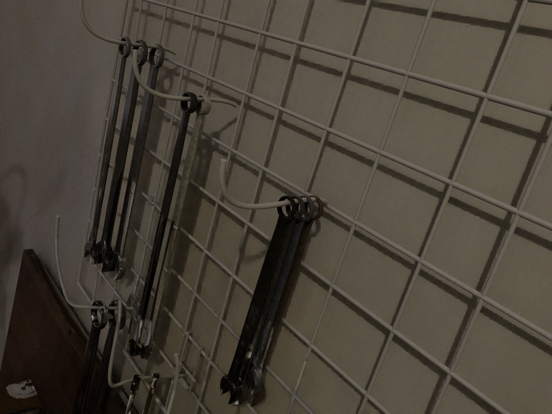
measured distance the spot at (x=135, y=50) to the hanging wrench near (x=276, y=237) - 18 centimeters
sensor-to-large wrench near (x=89, y=359) distance - 57 centimeters
the spot at (x=150, y=240) to the large wrench near (x=89, y=359) straight line - 16 centimeters
farther object (the spot at (x=150, y=240) | the spot at (x=37, y=73)) - the spot at (x=37, y=73)
the spot at (x=461, y=217) ↔ the spot at (x=455, y=179) distance - 3 centimeters
